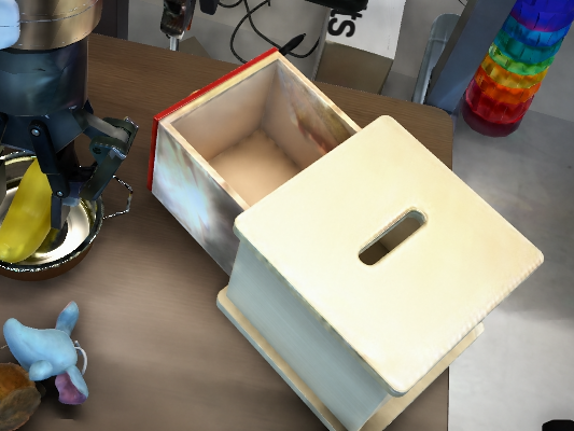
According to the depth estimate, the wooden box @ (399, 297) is 20 inches from the camera.
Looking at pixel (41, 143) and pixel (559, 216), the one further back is pixel (559, 216).
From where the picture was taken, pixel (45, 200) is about 24 inches away.
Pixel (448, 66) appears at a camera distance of 60 inches.
